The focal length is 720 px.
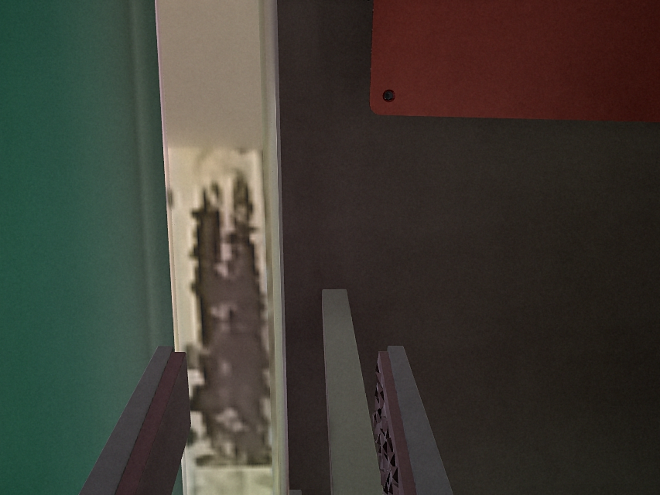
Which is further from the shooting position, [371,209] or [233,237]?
[371,209]

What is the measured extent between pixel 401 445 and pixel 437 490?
13 mm

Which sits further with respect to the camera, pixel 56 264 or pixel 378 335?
pixel 378 335

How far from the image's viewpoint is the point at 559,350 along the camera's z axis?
1.052 m

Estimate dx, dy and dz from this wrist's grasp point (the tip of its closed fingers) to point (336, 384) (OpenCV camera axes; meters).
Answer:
(0.017, 0.097, 0.518)

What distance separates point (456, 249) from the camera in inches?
40.09

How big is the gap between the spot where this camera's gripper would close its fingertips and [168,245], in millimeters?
119

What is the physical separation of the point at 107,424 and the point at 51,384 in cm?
2.7

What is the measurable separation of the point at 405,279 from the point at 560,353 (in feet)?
0.832

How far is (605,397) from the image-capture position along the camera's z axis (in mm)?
1068

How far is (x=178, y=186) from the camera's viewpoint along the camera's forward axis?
25.0cm

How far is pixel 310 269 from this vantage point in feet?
3.343

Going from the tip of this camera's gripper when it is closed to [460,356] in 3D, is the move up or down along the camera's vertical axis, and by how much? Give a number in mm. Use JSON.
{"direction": "down", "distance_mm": 126}

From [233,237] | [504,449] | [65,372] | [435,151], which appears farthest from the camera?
[504,449]

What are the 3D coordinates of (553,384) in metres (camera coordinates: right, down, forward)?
(0.327, 0.201, 1.062)

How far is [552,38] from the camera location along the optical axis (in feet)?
2.350

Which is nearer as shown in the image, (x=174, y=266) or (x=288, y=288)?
(x=174, y=266)

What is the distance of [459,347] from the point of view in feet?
3.436

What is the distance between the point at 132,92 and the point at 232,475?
0.479 ft

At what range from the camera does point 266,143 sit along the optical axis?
0.817ft

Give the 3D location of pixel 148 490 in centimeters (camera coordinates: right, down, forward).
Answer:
(-3.1, 4.1, 12.2)

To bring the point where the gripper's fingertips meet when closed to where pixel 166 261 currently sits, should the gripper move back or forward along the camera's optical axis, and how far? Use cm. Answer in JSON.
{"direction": "forward", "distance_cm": 10.5}

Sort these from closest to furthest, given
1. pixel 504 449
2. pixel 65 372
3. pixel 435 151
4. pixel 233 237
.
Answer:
pixel 233 237
pixel 65 372
pixel 435 151
pixel 504 449

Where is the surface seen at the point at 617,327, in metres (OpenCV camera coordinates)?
(0.413, 0.115, 1.047)

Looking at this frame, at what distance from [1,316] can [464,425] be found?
896mm

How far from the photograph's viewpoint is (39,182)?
26.0cm

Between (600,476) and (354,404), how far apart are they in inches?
24.93
